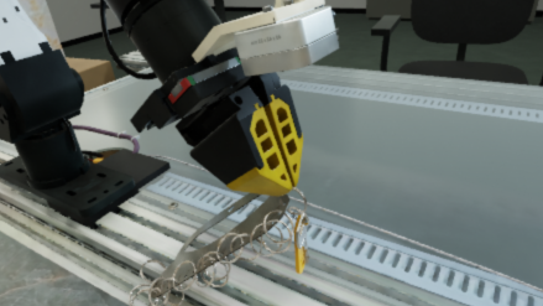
### Which is closest to the camera between the metal keyring holder at <214, 254> and the point at <264, 126>?
The point at <264, 126>

### what is distance of the point at <27, 61> to the camera
[mm]
About 380 mm

### What depth would a depth sensor at the camera report for the keys at <301, 236>? [mm]
About 273 mm

### Guess how far the point at <162, 94> is from the lens. [mm]
About 222 mm

